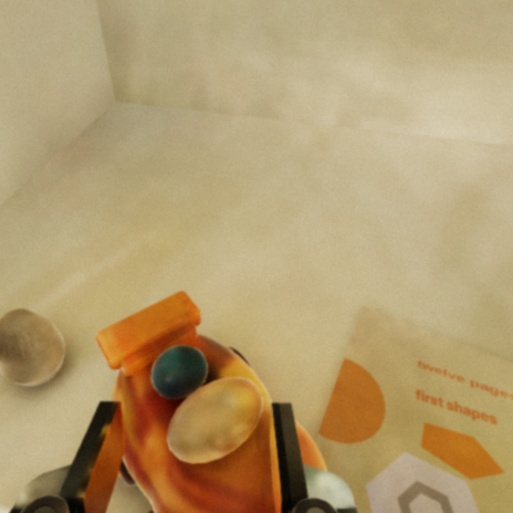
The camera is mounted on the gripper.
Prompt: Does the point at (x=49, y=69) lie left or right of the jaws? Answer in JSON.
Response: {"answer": "left"}

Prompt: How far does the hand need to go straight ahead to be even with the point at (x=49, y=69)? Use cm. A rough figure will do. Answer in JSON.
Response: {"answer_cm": 29}

